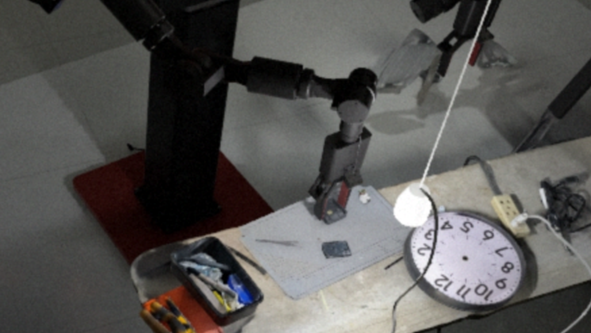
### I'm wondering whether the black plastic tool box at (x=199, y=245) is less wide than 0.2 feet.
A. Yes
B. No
B

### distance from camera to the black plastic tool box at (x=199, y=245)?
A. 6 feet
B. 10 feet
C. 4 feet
A

